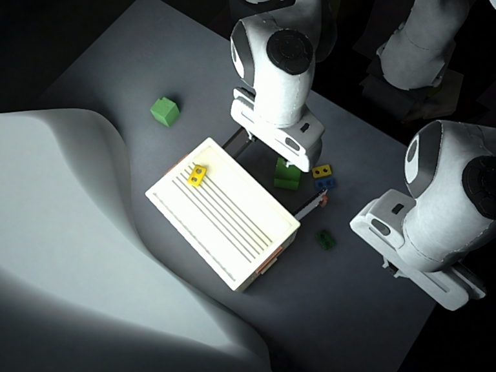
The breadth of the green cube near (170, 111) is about 7.1cm.
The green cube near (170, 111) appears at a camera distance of 95.6cm.
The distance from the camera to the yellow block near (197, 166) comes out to 76.4cm.
